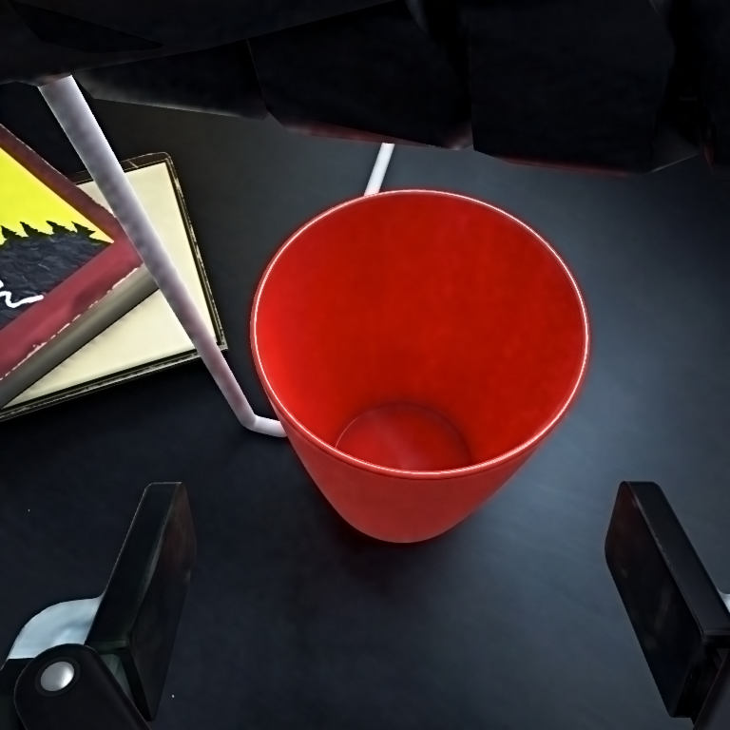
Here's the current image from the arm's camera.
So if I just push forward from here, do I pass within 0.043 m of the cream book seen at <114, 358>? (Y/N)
N
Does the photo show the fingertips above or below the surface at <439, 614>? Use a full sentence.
In the photo, the fingertips are above the surface at <439, 614>.
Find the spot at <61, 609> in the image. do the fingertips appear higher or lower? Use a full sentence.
The fingertips are higher in the image.
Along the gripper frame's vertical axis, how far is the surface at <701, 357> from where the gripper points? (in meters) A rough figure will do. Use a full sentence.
For the arm to point straight at the surface at <701, 357>, its up/down shift in the end effector's frame is 0.04 m down.
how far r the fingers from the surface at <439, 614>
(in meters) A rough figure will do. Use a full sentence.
The surface at <439, 614> sits 0.09 m from the gripper's fingertips.
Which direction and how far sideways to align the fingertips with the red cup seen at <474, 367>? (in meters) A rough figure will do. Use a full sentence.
The arm's lateral step to align the jaws with the red cup seen at <474, 367> is 0.03 m to the right.
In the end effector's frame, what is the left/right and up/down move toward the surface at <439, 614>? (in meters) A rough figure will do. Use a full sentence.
To center the surface at <439, 614> on the tool axis, the gripper moves 0.02 m to the right and 0.09 m down.
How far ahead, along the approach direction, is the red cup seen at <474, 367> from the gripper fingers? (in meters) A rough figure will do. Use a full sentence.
The axial distance from the jaws to the red cup seen at <474, 367> is 0.07 m.
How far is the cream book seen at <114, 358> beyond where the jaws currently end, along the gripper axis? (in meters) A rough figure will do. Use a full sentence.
The cream book seen at <114, 358> lies ahead of the gripper tips, along the gripper axis, by 0.09 m.
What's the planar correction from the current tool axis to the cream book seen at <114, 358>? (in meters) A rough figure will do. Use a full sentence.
The in-plane displacement from the gripper axis to the cream book seen at <114, 358> amounts to 0.10 m to the left and 0.03 m down.
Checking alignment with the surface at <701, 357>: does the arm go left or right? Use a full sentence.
Relative to my fingers, the surface at <701, 357> is on my right.
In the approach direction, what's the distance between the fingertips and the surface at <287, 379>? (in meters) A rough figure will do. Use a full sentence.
Along the tool axis, the surface at <287, 379> sits beyond the tool tip by 0.04 m.
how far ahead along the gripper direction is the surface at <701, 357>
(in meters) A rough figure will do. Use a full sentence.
The along-axis distance from the fingertips to the surface at <701, 357> works out to 0.11 m.
